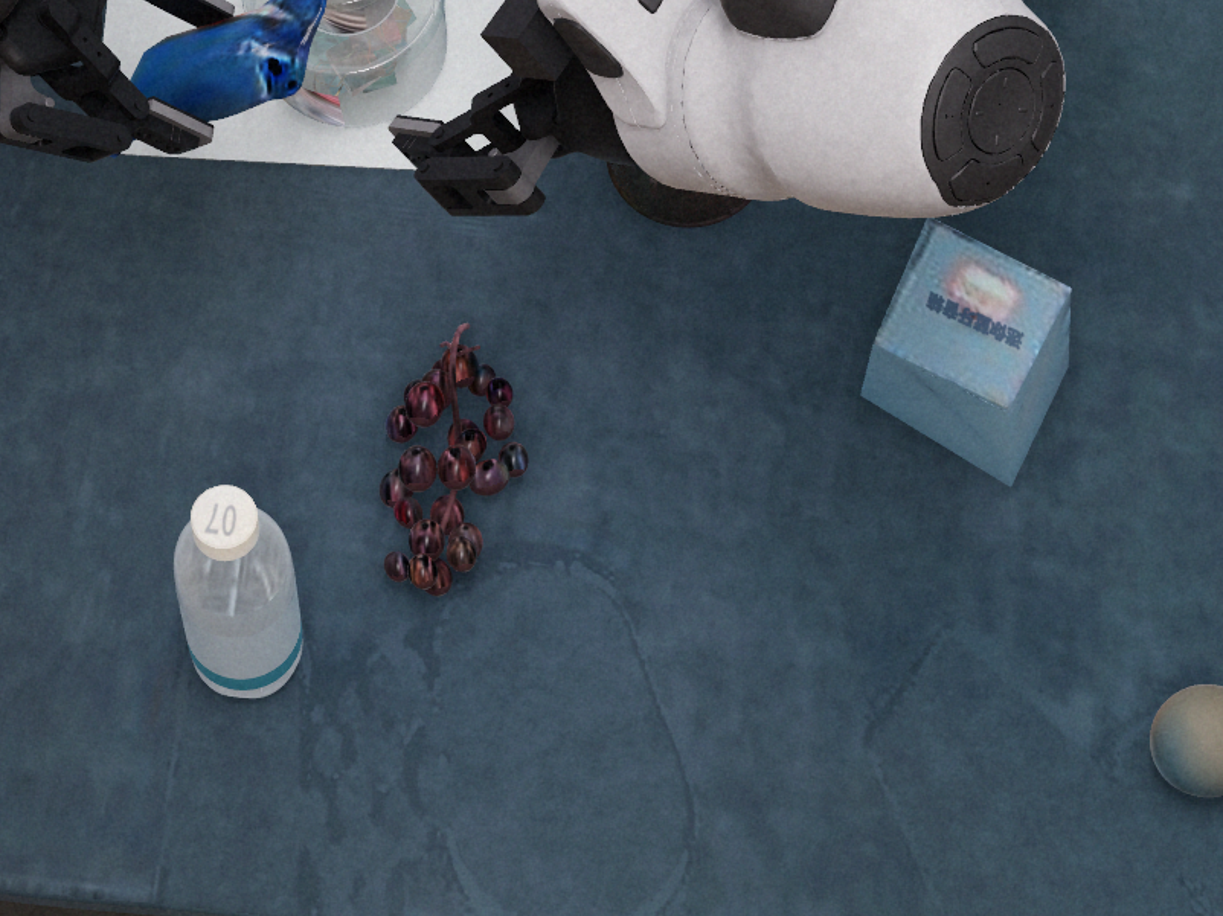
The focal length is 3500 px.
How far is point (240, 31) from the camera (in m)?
1.54
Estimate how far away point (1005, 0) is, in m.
1.25
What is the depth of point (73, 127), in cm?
150.2
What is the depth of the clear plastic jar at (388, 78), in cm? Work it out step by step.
Real size ≈ 7.8 cm
Opposite edges: (312, 118), (446, 48)
Size in the image = √((446 - 312)² + (118 - 48)²) = 151 px
Depth = focal length · real size / size in the image = 3500 · 7.8 / 151 = 180.8 cm
